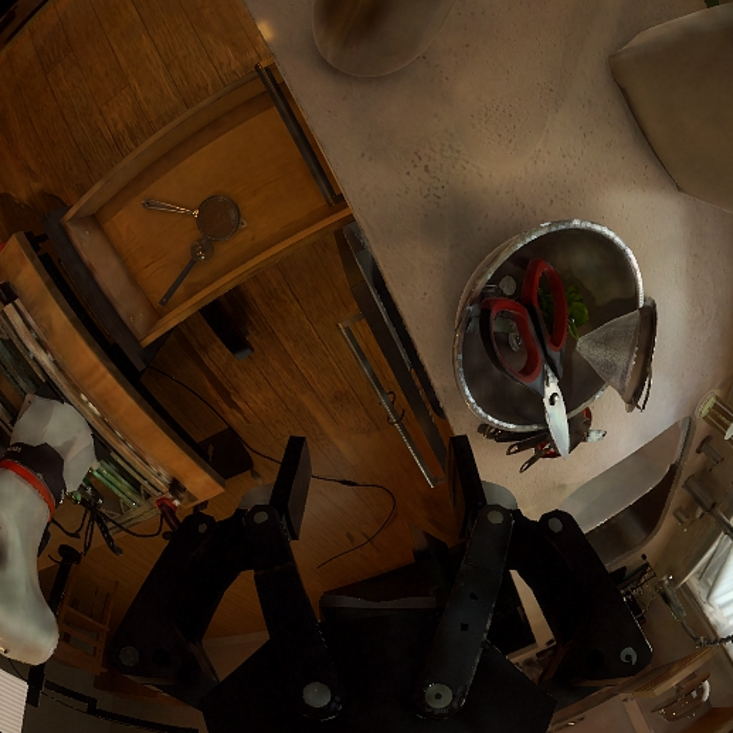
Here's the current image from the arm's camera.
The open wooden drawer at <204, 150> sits 18.3 inches from the camera.
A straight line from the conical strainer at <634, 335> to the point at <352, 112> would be 10.9 inches long.
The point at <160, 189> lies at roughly 19.0 inches from the camera.
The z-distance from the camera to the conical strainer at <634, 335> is 8.8 inches.
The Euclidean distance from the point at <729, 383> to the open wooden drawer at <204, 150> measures 43.1 inches.
